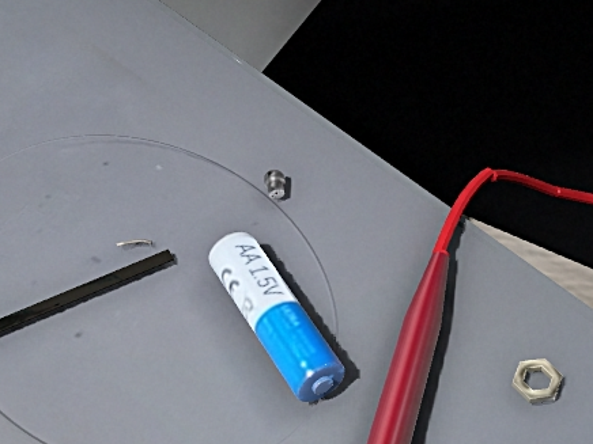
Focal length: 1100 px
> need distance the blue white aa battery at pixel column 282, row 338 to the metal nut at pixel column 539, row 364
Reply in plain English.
Best guess: 6 cm.
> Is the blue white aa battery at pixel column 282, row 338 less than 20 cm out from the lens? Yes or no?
no
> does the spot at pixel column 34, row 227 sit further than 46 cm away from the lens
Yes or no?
no
